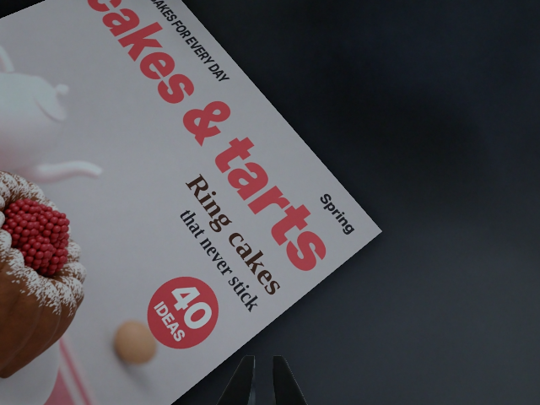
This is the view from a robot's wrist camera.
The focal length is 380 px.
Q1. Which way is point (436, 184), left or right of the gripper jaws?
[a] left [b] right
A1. b

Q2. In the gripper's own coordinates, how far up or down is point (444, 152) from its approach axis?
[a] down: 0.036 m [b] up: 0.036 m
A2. b

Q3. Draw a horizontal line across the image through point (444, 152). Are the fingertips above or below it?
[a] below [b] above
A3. a

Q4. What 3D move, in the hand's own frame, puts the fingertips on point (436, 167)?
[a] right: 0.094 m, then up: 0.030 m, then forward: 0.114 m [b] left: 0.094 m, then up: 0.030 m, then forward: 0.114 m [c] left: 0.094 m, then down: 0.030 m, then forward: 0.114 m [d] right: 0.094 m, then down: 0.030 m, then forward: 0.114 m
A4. a

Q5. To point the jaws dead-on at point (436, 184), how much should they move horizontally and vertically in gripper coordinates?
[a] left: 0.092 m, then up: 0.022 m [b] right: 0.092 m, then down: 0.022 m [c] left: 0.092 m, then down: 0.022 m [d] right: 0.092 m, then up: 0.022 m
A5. d

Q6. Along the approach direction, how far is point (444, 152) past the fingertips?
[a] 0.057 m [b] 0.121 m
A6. b

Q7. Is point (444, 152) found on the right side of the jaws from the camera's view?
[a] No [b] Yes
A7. b

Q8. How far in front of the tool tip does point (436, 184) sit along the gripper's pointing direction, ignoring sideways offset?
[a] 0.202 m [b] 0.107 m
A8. b

